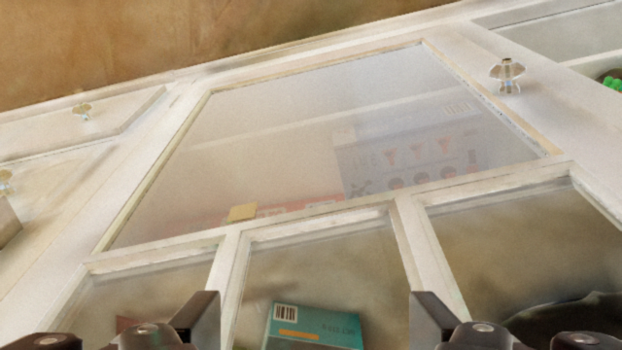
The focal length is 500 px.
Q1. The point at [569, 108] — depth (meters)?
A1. 0.457m

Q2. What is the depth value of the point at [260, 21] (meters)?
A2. 1.032m

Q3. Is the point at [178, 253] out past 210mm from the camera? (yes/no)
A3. yes

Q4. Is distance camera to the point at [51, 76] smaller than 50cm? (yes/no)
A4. no

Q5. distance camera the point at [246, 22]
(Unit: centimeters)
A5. 103.3cm

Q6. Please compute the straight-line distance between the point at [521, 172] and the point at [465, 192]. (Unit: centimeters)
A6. 4.5cm

